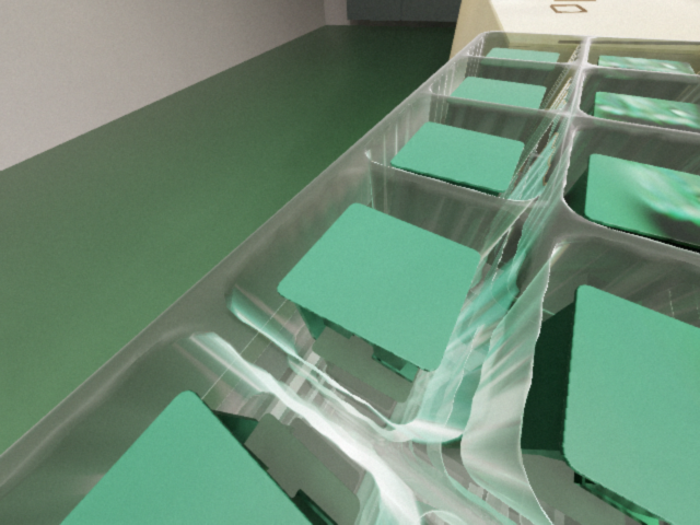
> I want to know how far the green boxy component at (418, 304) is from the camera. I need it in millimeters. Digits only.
79
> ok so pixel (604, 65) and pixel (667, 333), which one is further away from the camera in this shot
pixel (604, 65)
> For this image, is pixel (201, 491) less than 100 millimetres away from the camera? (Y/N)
Y
